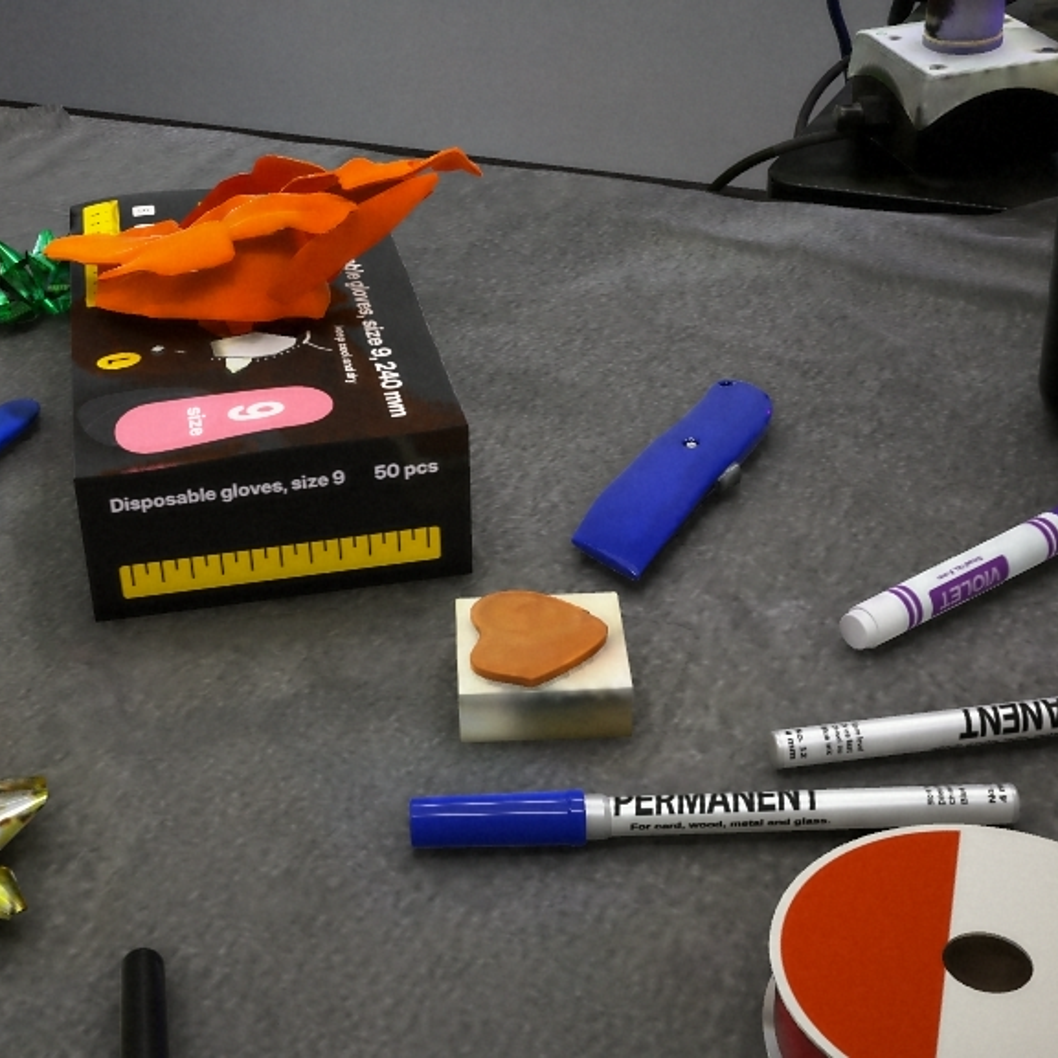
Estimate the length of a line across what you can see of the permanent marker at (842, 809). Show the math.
Physical size ≈ 11.6 cm
Edge pixels: (586, 816), (1019, 805)
Size in pixels = √((1019 - 586)² + (816 - 805)²) = 433 px
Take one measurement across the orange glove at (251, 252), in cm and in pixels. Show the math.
Physical size ≈ 14.4 cm
Edge pixels: (108, 310), (475, 164)
Size in pixels = √((475 - 108)² + (310 - 164)²) = 395 px
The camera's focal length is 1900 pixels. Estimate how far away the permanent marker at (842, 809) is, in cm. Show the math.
Distance = focal length × physical size / size in pixels = 1900 × 11.6 / 433 = 50.9 cm
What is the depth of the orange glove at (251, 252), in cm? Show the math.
Distance = focal length × physical size / size in pixels = 1900 × 14.4 / 395 = 69.3 cm
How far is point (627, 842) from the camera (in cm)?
52.6
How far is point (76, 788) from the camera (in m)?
0.566
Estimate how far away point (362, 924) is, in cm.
50.7
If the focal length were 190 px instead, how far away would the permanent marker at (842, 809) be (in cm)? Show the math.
Distance = focal length × physical size / size in pixels = 190 × 11.6 / 433 = 5.1 cm
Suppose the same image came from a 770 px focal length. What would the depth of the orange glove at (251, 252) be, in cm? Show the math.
Distance = focal length × physical size / size in pixels = 770 × 14.4 / 395 = 28.1 cm
